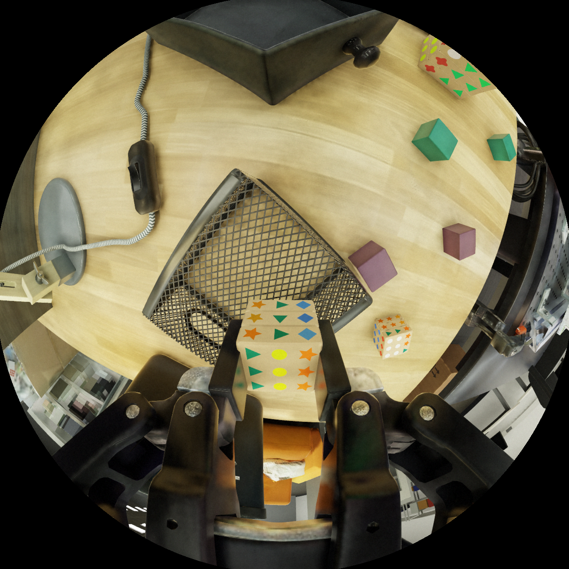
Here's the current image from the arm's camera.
the purple cube seen at (377, 266) depth estimate:
13.3 centimeters.
the dark mesh basket seen at (219, 196) depth estimate:
8.1 centimeters.
the black lamp cable switch seen at (138, 177) depth estimate:
10.8 centimeters.
